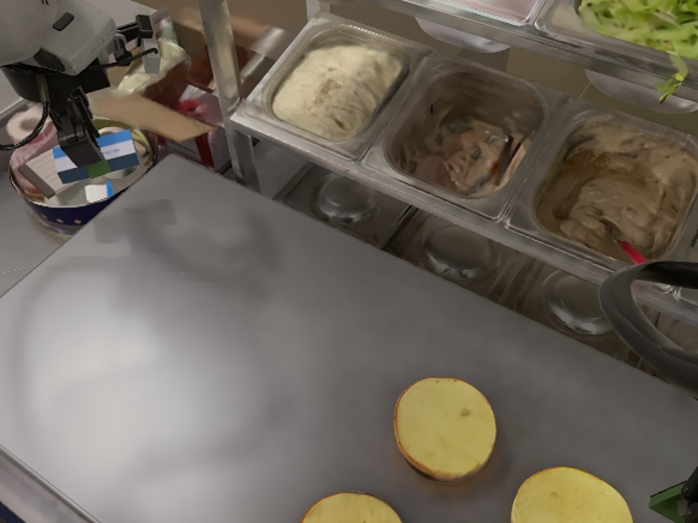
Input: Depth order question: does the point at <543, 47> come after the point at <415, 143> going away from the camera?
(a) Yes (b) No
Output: b
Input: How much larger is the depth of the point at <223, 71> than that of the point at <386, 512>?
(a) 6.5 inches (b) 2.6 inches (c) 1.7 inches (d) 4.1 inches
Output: a
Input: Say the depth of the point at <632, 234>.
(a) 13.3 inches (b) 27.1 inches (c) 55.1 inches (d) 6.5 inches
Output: b
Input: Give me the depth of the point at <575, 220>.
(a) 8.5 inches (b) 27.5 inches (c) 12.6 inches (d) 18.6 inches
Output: b
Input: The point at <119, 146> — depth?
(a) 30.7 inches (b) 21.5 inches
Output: a
